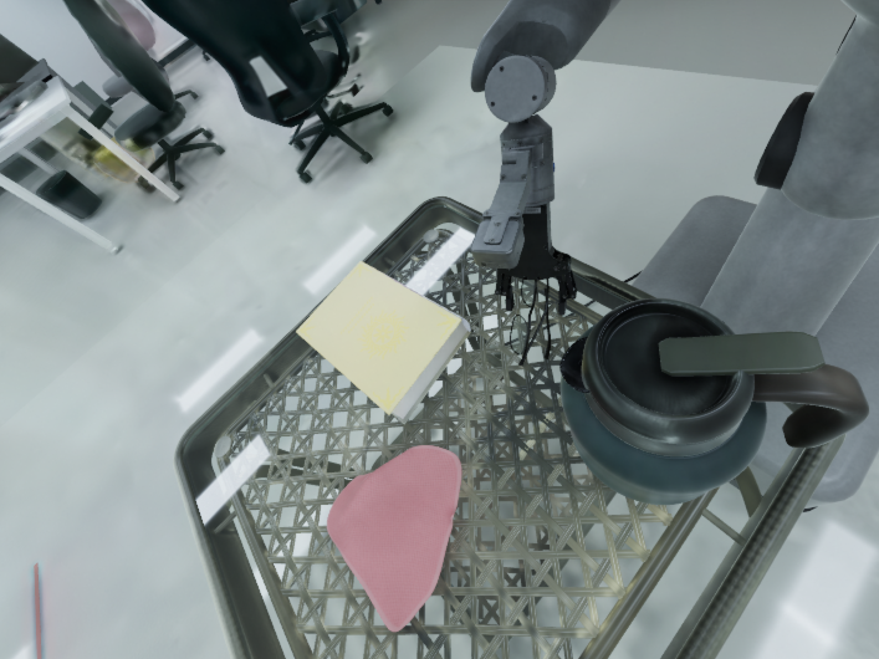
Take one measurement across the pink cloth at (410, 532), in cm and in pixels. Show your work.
True size ≈ 13.5 cm
Opposite edges: (350, 570), (457, 504)
Apparent size = √((457 − 350)² + (570 − 504)²) = 126 px
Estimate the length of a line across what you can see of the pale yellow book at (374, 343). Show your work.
True size ≈ 15.4 cm
Opposite edges: (349, 379), (413, 290)
Apparent size = √((413 − 349)² + (379 − 290)²) = 110 px
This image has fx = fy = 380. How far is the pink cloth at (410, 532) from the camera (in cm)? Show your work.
Distance = focal length × true size ÷ apparent size = 380 × 13.5 ÷ 126 = 40.7 cm
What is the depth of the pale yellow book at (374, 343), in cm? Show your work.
Distance = focal length × true size ÷ apparent size = 380 × 15.4 ÷ 110 = 53.2 cm
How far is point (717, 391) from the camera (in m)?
0.233
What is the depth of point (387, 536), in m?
0.424
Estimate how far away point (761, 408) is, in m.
0.258
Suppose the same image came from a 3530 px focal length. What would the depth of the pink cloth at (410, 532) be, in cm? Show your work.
Distance = focal length × true size ÷ apparent size = 3530 × 13.5 ÷ 126 = 378.2 cm
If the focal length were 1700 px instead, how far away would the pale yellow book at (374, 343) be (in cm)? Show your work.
Distance = focal length × true size ÷ apparent size = 1700 × 15.4 ÷ 110 = 238.0 cm
